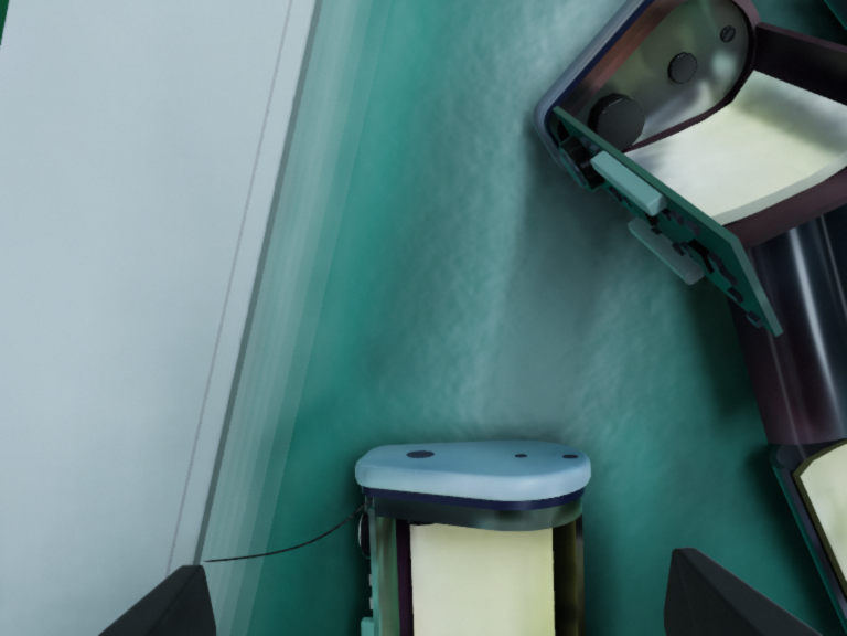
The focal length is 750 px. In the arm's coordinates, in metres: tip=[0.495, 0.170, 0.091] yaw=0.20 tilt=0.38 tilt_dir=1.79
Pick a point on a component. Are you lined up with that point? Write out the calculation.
Component: at (427, 531)
Spot straight below the gripper: (437, 538)
Gap right in the image ~ -0.002 m
Gap up in the image ~ 0.001 m
Image right, in the arm's axes = (cos(yaw), sin(yaw)) = (cos(0.20), sin(0.20)) = (0.980, 0.199)
Image up, in the arm's axes = (-sin(yaw), cos(yaw)) = (-0.199, 0.980)
Move = gap right * image right + gap up * image up = -0.002 * (0.980, 0.199) + 0.001 * (-0.199, 0.980) = (-0.002, 0.001) m
Target = tip + move = (0.495, 0.170) + (-0.002, 0.001) = (0.493, 0.171) m
Distance to move = sqrt((-0.002)**2 + 0.001**2) = 0.002 m
Lined up (within 0.02 m)? 0.002 < 0.02, so yes
